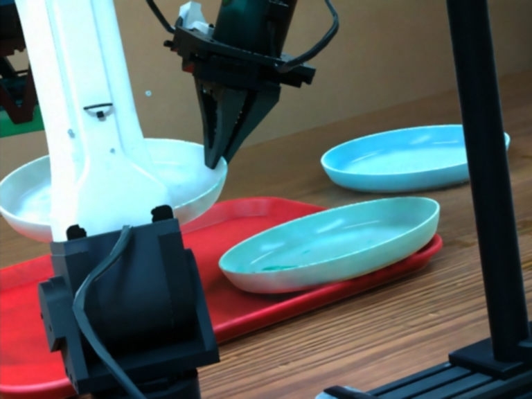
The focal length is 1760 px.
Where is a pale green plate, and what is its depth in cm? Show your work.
Pixel: (355, 244)
Opposite edges: (225, 274), (438, 218)
Apparent size = √((438 - 225)² + (274 - 218)²) = 220 px
Real size ≈ 17.2 cm
Distance from the camera = focal length × real size / apparent size = 1760 × 17.2 / 220 = 137.6 cm
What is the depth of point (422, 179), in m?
1.625
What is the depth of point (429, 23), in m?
2.044
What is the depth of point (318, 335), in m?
1.288
